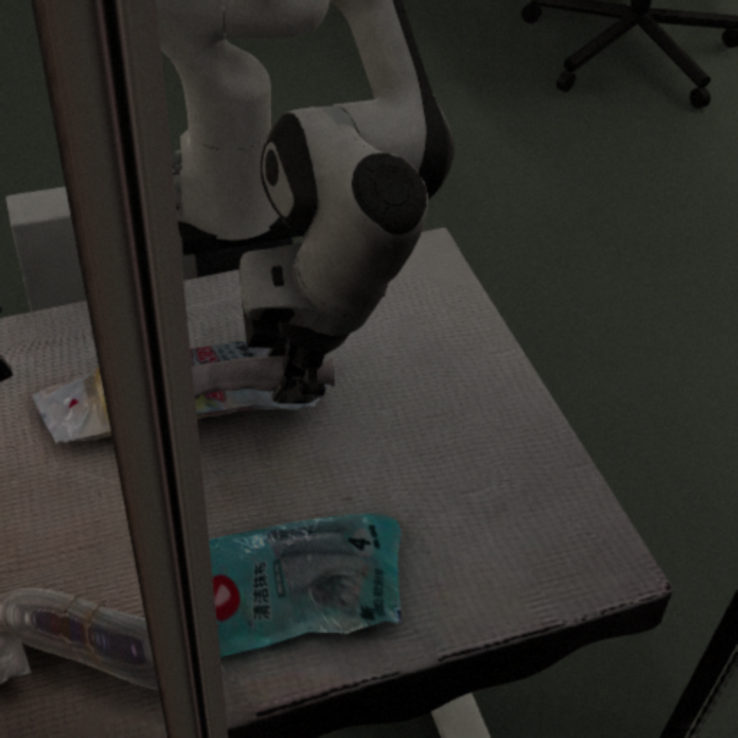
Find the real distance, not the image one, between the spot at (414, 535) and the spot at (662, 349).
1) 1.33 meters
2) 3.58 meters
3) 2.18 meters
1
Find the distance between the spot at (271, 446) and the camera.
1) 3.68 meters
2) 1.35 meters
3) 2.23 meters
2
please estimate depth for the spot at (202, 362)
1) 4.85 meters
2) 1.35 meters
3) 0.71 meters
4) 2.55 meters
2
